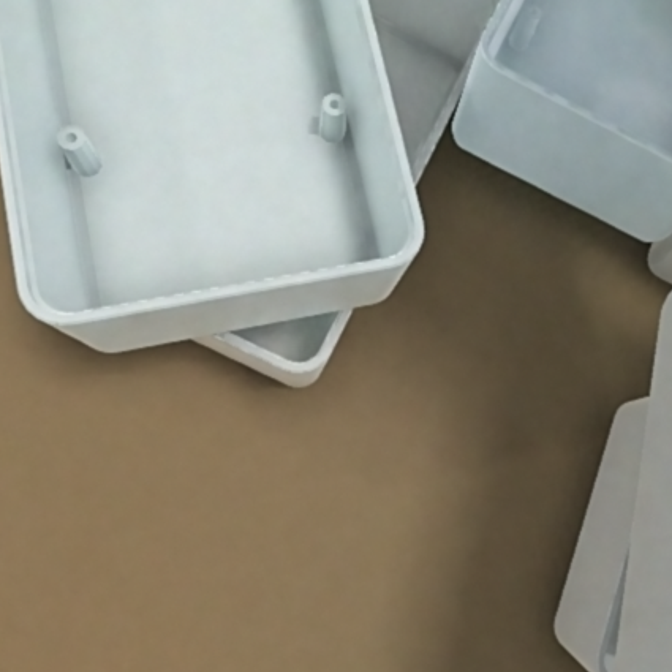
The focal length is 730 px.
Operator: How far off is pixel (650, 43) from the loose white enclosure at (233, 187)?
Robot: 10.9 centimeters
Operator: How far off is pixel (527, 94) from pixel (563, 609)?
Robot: 9.7 centimeters
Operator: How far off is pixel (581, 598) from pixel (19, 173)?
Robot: 11.5 centimeters
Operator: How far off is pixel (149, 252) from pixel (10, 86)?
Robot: 3.1 centimeters
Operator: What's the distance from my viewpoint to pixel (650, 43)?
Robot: 16.7 centimeters
